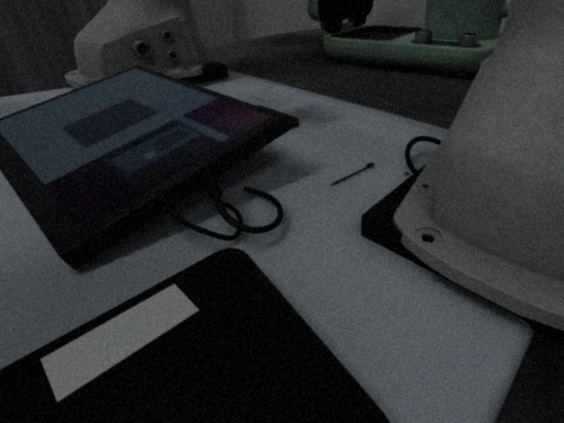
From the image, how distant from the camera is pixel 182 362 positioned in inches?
5.95

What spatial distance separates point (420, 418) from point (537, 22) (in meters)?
0.213

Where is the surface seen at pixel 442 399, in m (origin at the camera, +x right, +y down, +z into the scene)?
(0.069, 0.077, 0.143)

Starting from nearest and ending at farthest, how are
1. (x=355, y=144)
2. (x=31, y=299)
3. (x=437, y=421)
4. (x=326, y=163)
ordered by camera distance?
(x=437, y=421)
(x=31, y=299)
(x=326, y=163)
(x=355, y=144)

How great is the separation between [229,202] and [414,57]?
499mm

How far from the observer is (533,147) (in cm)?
14.7

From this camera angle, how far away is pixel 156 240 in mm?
250

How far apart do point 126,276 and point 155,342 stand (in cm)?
7.6

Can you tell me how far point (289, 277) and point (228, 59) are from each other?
2.388 feet

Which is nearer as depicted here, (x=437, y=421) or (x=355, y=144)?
(x=437, y=421)

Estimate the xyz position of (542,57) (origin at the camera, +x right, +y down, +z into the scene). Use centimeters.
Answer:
(14.6, -8.6, 15.8)

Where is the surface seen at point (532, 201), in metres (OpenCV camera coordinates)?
(0.123, -0.005, 0.147)

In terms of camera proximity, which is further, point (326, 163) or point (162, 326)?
point (326, 163)

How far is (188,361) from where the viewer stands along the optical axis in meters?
0.151

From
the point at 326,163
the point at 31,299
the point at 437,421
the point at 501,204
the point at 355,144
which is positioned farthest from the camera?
the point at 355,144

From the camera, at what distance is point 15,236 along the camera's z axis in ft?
0.876

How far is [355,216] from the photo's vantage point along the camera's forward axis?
0.827 ft

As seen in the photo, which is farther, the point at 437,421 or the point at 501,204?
the point at 501,204

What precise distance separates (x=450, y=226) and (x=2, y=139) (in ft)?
1.296

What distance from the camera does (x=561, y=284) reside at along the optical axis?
0.500 ft

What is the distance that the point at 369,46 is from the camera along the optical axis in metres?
0.622

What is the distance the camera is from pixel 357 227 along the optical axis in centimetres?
24.1

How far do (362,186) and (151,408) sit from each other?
0.680 feet
